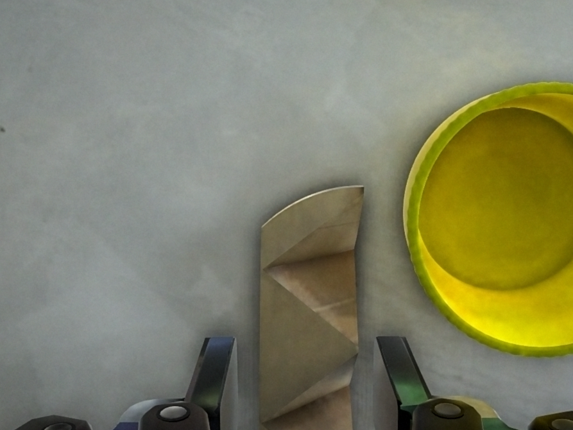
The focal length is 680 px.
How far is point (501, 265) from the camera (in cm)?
17.4
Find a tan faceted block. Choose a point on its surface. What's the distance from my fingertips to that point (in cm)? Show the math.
Where the fingertips would meet: pixel (306, 375), depth ~ 16.4 cm
Tan faceted block: pixel (312, 268), depth ~ 16.2 cm
Ahead = object depth - fingertip depth = 16.2 - 16.4 = -0.2 cm
Right of the fingertips ~ 0.2 cm
Down from the fingertips ~ -2.6 cm
Distance = sqrt(ahead**2 + right**2 + down**2) = sqrt((-0.2)**2 + 0.2**2 + (-2.6)**2) = 2.6 cm
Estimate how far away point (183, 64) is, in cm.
17.3
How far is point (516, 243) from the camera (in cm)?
17.5
